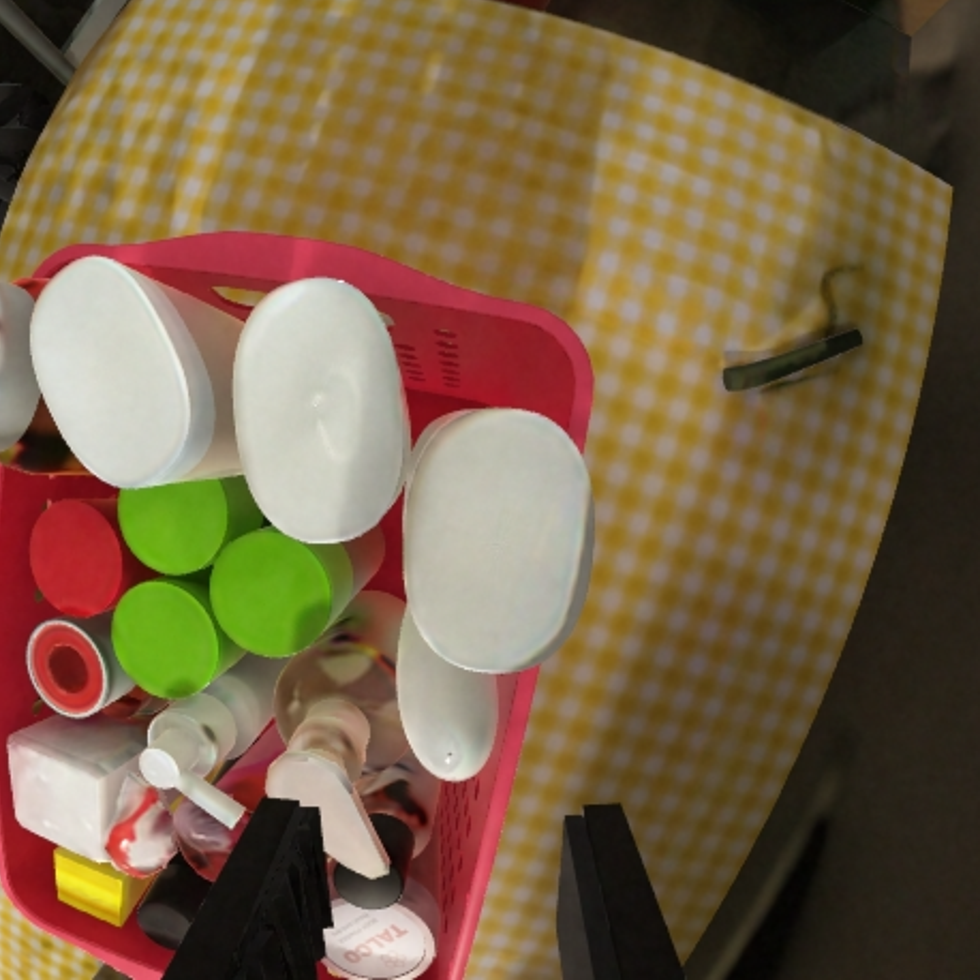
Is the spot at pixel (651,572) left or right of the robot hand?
Right, as far as I can tell.

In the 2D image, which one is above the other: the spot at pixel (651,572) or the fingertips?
In the 2D image, the spot at pixel (651,572) is above the fingertips.

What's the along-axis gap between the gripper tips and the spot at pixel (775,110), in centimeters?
About 25.4 cm along the axis.

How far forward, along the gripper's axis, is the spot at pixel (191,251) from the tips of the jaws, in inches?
About 3.8 in, forward only.

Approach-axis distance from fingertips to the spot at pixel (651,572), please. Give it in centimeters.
Approximately 22.6 cm.

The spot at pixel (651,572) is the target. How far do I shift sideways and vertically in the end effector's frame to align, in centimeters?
Shift 9.2 cm right and 1.2 cm down.

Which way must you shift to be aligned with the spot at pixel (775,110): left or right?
From what I can see, right.

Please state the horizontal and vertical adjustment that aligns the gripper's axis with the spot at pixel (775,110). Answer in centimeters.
You'd move 17.4 cm right and 24.2 cm up.

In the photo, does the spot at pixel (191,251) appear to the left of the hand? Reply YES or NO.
YES.

